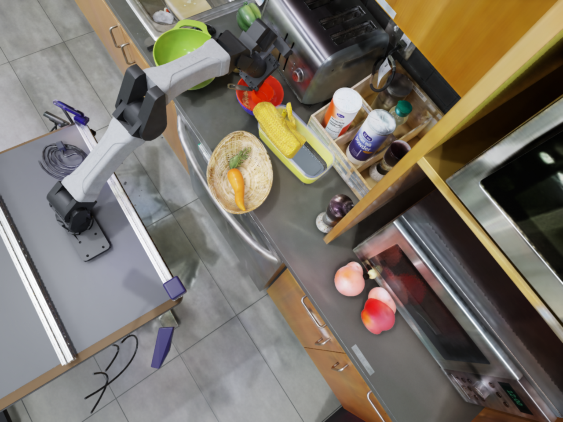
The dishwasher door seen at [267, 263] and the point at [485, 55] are 32.9 inches apart.
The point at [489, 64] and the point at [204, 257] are 58.6 inches apart.
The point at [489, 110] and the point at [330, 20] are 25.0 inches apart.
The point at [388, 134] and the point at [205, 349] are 49.8 inches apart.
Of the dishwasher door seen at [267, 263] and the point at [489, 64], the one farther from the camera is the dishwasher door seen at [267, 263].
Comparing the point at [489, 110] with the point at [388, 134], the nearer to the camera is the point at [489, 110].
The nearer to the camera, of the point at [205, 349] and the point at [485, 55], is the point at [485, 55].
